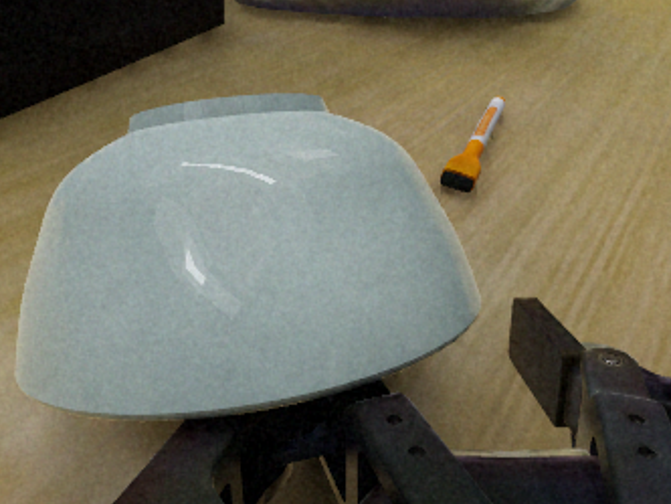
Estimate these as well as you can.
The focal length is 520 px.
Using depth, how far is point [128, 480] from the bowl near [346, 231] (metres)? Approximately 0.109 metres.
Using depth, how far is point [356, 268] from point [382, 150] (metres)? Approximately 0.035 metres.
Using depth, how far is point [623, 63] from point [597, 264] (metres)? Approximately 0.307 metres.
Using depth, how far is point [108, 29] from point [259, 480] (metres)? Approximately 0.324 metres.
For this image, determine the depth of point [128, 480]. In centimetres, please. I'd estimate 15.8 centimetres.
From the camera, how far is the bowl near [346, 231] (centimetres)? Roughly 10.7 centimetres from the viewpoint.
